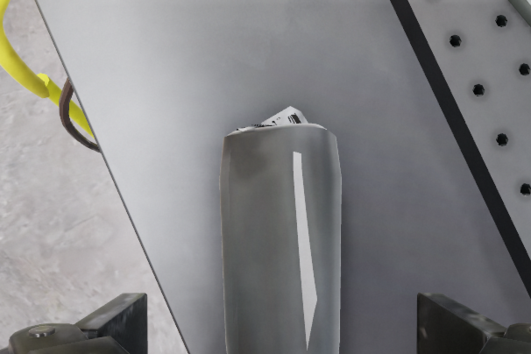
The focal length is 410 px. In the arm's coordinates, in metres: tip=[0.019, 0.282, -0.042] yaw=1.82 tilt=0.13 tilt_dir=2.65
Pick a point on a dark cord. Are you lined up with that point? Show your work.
Dark cord: at (65, 97)
Going straight down, the gripper lands at: (273, 309)
Gap right in the image ≈ -0.113 m
Gap up in the image ≈ 0.110 m
Image right, in the arm's axes = (cos(yaw), sin(yaw)) = (cos(1.82), sin(1.82)) = (-0.247, 0.969)
Image up, in the arm's axes = (-sin(yaw), cos(yaw)) = (-0.969, -0.247)
Move = gap right · image right + gap up · image up = -0.113 · (-0.247, 0.969) + 0.110 · (-0.969, -0.247) = (-0.079, -0.137) m
New position = tip + move = (0.019, 0.282) + (-0.079, -0.137) = (-0.060, 0.145) m
Length of the move = √((-0.079)² + (-0.137)²) = 0.158 m
Lined up (within 0.02 m)? 0.158 ≥ 0.02, so no
